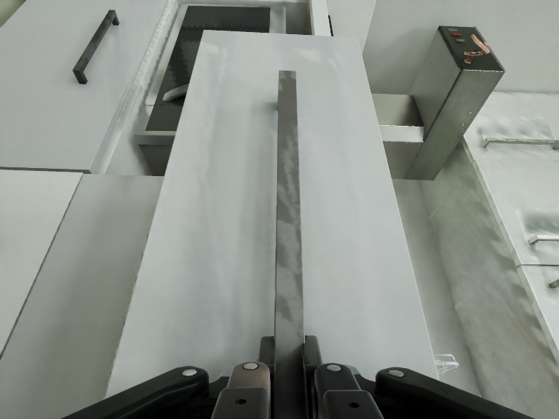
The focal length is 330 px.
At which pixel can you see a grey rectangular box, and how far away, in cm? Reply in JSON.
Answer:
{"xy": [445, 66], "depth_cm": 88.2}

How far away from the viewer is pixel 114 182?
51.0cm

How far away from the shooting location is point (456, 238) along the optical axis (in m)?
1.057

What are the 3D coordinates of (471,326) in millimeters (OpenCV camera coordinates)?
(559, 343, 964)

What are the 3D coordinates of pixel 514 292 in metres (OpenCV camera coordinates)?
(0.568, 0.200, 0.801)

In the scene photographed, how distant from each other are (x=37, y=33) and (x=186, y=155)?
773 millimetres

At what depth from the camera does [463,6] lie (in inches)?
37.20

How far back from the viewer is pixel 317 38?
1.085ft

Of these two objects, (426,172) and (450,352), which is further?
(426,172)

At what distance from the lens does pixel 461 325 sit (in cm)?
101.1

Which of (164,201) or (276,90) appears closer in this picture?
(164,201)

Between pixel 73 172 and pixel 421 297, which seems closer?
pixel 73 172

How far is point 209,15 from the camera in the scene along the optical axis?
875mm

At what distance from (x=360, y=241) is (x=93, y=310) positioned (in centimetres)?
35.4

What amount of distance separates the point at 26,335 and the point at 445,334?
1.034 metres

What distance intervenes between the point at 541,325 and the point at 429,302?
1.161 feet

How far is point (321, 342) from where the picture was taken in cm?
16.6

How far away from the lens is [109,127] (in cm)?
58.2
